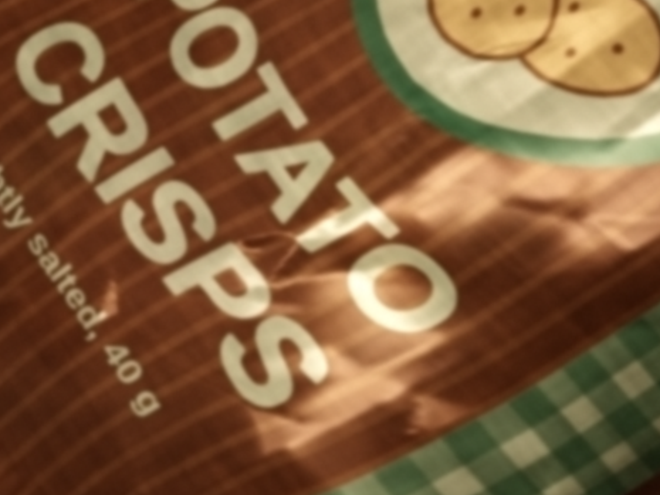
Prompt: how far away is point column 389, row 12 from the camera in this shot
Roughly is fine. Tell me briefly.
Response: Looks like 61 cm.

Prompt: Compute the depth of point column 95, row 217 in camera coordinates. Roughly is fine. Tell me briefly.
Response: Roughly 61 cm from the viewpoint.

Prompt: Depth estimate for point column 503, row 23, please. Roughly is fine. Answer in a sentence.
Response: I'd estimate 61 cm.

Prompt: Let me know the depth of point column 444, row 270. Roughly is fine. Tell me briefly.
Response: Looks like 58 cm.

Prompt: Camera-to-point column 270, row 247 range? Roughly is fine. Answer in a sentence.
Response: That's 59 cm.

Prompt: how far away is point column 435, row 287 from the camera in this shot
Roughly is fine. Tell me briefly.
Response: About 58 cm from the camera.

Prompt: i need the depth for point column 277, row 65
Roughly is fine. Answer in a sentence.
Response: The depth is 61 cm.

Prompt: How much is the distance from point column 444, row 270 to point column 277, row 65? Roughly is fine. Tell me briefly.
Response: Straight line: 5 cm.

